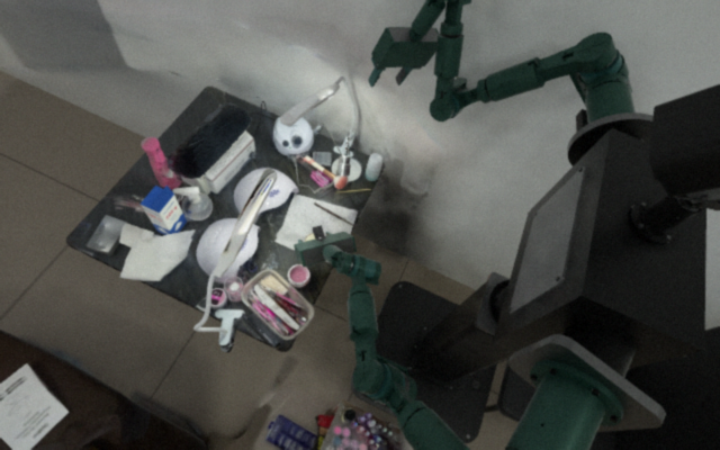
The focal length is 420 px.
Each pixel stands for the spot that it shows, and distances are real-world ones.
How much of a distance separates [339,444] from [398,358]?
0.35m

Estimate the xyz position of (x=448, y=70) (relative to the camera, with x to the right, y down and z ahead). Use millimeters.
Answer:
(207, -362, 975)

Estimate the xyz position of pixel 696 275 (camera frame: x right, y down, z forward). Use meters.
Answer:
(0.462, 0.069, 0.571)

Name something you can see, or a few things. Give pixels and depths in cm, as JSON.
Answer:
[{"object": "white blue package", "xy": [164, 219], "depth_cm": 114.8}, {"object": "white paper towel sheet", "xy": [304, 217], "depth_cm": 133.4}]

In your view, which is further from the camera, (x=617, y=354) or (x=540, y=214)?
(x=540, y=214)

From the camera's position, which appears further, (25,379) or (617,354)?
(25,379)

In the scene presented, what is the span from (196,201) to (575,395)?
105.7 cm

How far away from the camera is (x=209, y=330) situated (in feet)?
3.47

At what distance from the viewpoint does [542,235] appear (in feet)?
2.49

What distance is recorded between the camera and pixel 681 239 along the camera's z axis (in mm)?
596

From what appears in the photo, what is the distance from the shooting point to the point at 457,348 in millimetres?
1151

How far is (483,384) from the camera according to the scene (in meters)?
1.52

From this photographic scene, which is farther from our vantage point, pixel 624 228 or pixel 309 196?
pixel 309 196

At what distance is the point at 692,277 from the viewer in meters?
0.57

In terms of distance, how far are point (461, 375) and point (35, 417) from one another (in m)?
1.22

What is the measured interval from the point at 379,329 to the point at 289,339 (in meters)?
0.53

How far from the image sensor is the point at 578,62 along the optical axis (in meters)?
0.85

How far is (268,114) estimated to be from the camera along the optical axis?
1.51 metres
